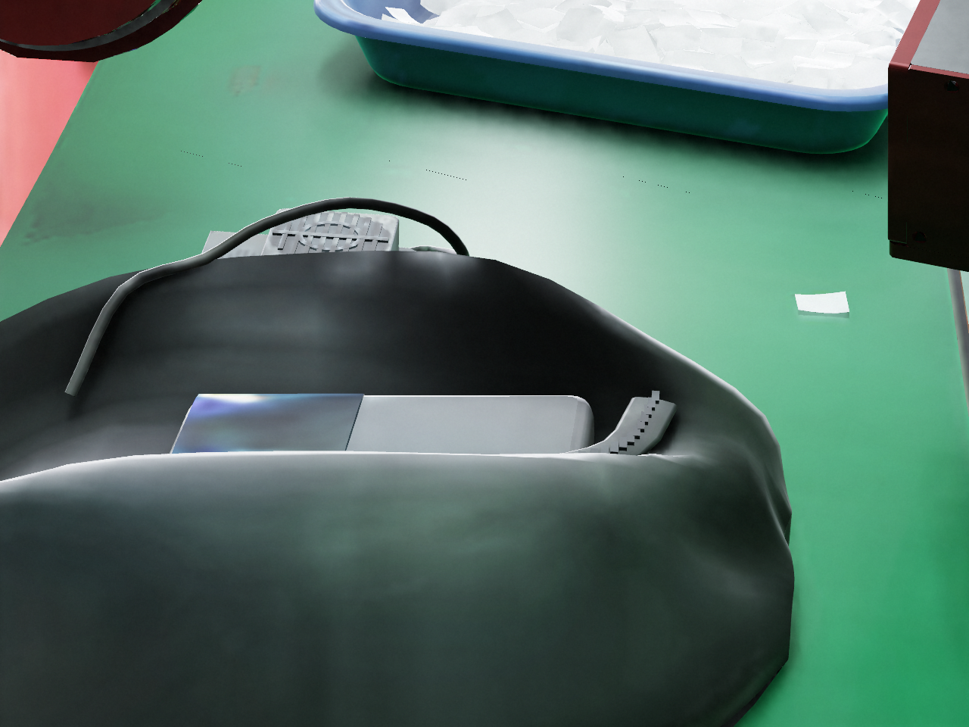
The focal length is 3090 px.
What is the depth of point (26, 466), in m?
0.929
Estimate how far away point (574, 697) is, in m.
0.809
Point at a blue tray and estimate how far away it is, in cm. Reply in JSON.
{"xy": [412, 55], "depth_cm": 123.8}
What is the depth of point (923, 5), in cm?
90.4
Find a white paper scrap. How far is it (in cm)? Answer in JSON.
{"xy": [821, 304], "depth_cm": 109.2}
